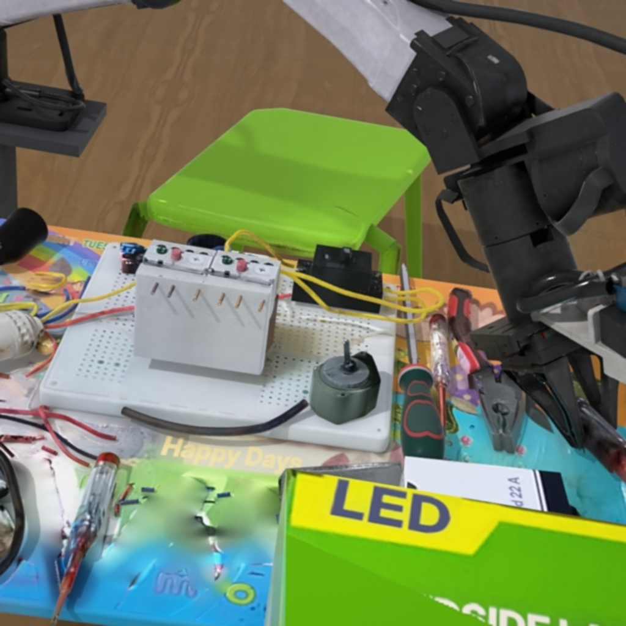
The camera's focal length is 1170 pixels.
Please report the distance between the lens and the small motor near (356,390).
[A] 439 mm
[B] 1448 mm
[C] 797 mm
Answer: [C]
Which one is closer up, the spot at pixel (175,252) or the spot at pixel (353,300)?
[A] the spot at pixel (353,300)
[B] the spot at pixel (175,252)
Answer: [B]
Figure out whether the small clear tester screwdriver near (439,356) or the spot at pixel (416,519) is nearer the camera.
[A] the small clear tester screwdriver near (439,356)
[B] the spot at pixel (416,519)
Answer: [B]
Could you estimate how far the spot at pixel (436,461) is from the camera?
[A] 950 mm
[B] 670 mm
Answer: [B]
In this photo, does the white lamp socket near (16,339) lie less than 1300 mm from the point the shot was taken from?
[A] No
[B] Yes
Answer: [B]
Which is more close to camera, the spot at pixel (577,196) or the spot at pixel (16,128)?
[A] the spot at pixel (577,196)
[B] the spot at pixel (16,128)
Answer: [A]
How far does the spot at pixel (3,104) lie from the point of view of this shot?
[A] 1105 mm
[B] 4752 mm
[C] 2922 mm
[D] 1797 mm
Answer: [A]
